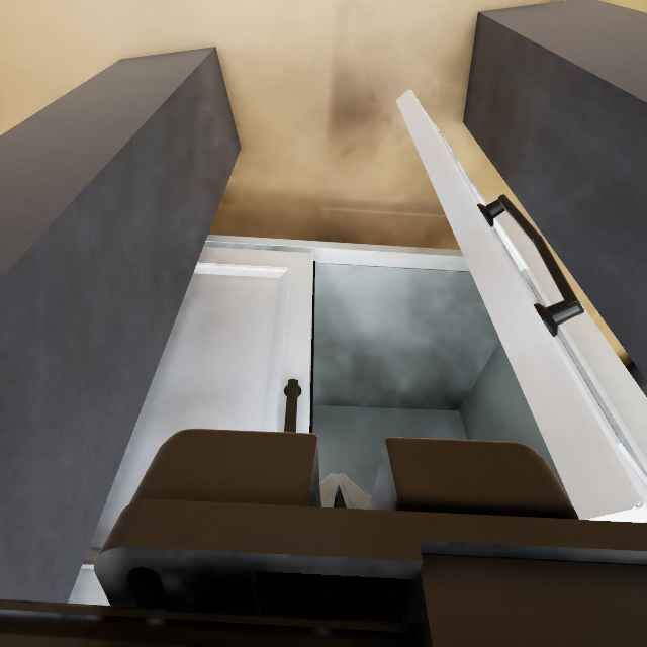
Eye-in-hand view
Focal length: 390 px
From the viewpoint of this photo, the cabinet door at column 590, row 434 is 13 centimetres away.
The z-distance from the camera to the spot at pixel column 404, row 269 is 59 centimetres.
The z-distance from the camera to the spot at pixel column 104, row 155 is 29 centimetres.
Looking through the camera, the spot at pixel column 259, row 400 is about 39 centimetres away.
